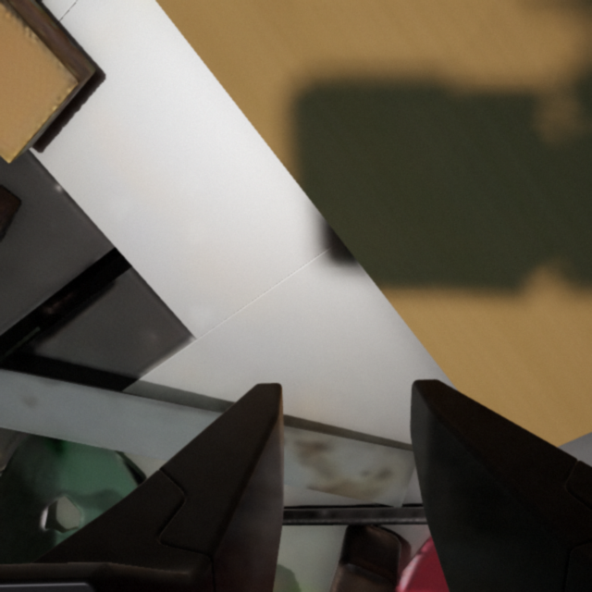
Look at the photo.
### The spot at pixel [36, 322] and the spot at pixel [302, 492]: which of them is farther from the lens?
a: the spot at pixel [302, 492]
b: the spot at pixel [36, 322]
b

### The spot at pixel [43, 296] and the spot at pixel [219, 19]: which of them is farther from the lens?
a: the spot at pixel [219, 19]
b: the spot at pixel [43, 296]
b

### The spot at pixel [227, 370] and the spot at pixel [209, 142]: which of them is farther from the lens?
a: the spot at pixel [227, 370]
b: the spot at pixel [209, 142]
a

